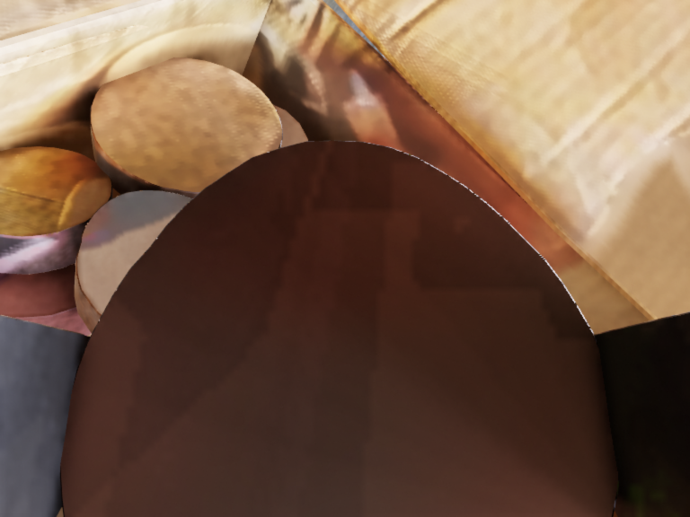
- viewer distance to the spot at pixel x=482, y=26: 0.256 meters
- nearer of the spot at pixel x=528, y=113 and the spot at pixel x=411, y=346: the spot at pixel x=411, y=346
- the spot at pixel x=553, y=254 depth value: 0.250 meters
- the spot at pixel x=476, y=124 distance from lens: 0.244 meters
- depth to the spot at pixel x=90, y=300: 0.189 meters
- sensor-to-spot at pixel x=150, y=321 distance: 0.073 meters
